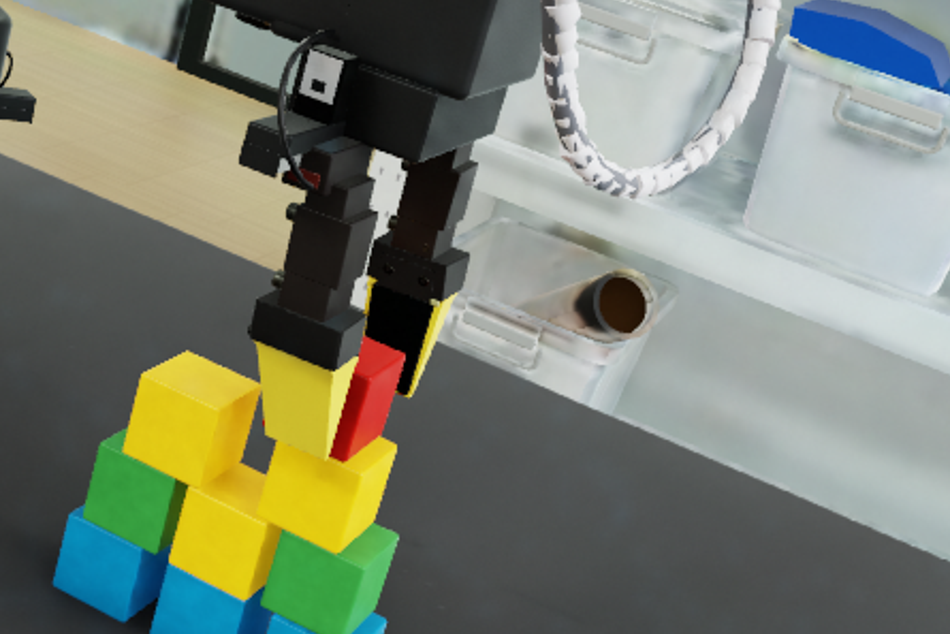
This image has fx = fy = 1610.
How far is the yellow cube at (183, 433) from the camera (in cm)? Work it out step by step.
Physical size ≈ 4.1 cm
Opposite edges: (165, 473), (215, 363)
Apparent size = √((215 − 165)² + (473 − 363)²) = 121 px
Depth = focal length × physical size / apparent size = 1610 × 4.1 / 121 = 54.6 cm
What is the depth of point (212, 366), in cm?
53.5
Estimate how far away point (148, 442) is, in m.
0.521
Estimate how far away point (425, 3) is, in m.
0.428
